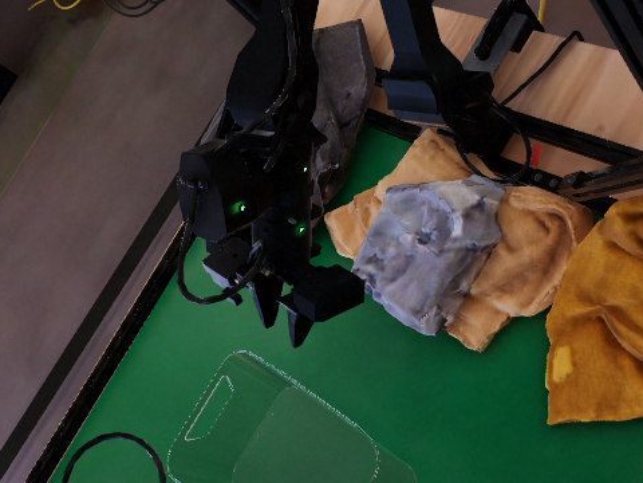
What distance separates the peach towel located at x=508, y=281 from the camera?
100.4 centimeters
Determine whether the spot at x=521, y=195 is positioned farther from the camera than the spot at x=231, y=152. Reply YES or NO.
YES
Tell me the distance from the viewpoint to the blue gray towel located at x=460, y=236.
100.4 centimeters
